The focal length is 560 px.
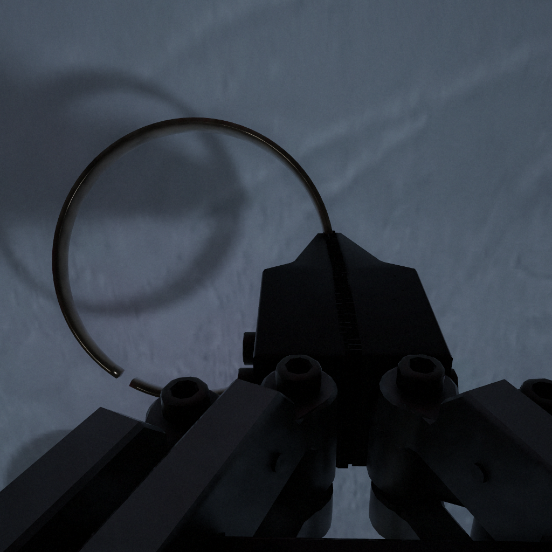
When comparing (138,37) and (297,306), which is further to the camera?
(138,37)

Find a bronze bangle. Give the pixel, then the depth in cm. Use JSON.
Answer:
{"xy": [105, 163], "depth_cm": 12.9}

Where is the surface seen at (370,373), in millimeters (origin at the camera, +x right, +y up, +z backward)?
(13, -13, -75)

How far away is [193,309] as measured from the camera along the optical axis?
0.518 ft

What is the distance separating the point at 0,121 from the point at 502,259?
0.148m

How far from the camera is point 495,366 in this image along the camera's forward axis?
156 millimetres

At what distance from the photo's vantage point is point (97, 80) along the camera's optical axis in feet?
0.525

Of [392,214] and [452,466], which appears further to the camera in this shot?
[392,214]

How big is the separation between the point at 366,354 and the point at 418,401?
12mm

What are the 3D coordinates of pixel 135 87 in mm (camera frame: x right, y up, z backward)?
(-40, 54, -159)

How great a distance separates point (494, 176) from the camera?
0.503 feet

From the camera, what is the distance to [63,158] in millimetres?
159

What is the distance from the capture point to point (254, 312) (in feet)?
0.517

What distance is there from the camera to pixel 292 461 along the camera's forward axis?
2.39 inches

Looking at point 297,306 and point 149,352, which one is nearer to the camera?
point 297,306

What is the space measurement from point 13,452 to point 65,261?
0.241ft

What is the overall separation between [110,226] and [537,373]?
127 millimetres

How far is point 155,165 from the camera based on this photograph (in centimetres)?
15.7
